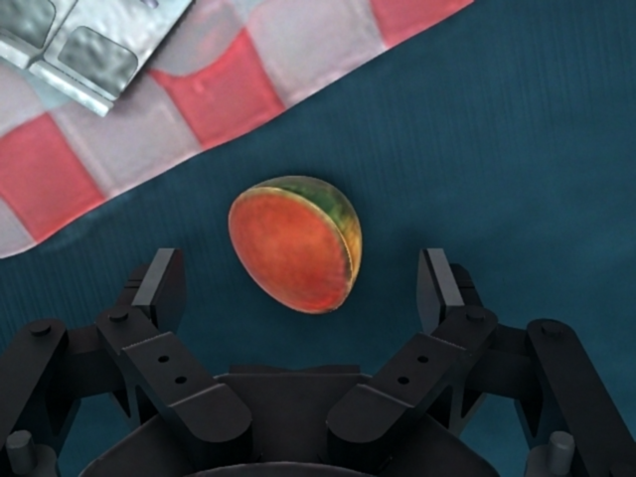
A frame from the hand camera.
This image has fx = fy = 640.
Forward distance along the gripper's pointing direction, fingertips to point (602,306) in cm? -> 4.8 centimeters along the approach axis.
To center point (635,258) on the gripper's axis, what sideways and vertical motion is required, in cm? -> It's 13.9 centimeters to the right and 2.2 centimeters down in the gripper's frame.
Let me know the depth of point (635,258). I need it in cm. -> I'd estimate 26.8 centimeters.
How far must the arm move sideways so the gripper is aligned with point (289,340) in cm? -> Should be 0.7 centimeters to the left.
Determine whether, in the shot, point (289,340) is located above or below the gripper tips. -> In the shot, point (289,340) is below the gripper tips.
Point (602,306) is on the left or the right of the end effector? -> I'm going with right.
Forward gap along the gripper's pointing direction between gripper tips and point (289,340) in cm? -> 4.8 centimeters or so.
